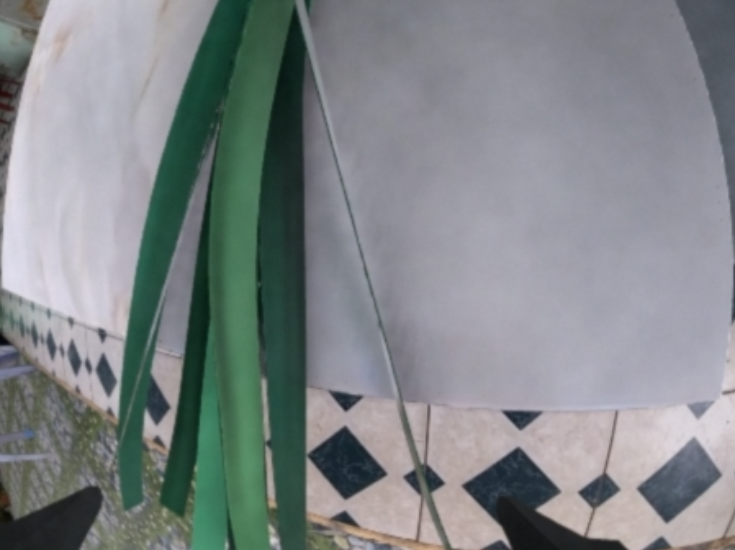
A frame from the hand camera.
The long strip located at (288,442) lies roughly 2.7 centimetres from the fingertips.
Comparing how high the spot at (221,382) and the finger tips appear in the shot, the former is higher.
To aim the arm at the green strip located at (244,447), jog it 1.7 centimetres to the left and 0.2 centimetres up.
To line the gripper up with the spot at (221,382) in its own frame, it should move 2.1 centimetres to the left and 2.6 centimetres up.
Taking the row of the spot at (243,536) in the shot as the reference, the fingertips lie above it.
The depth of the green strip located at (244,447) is 10.2 centimetres.
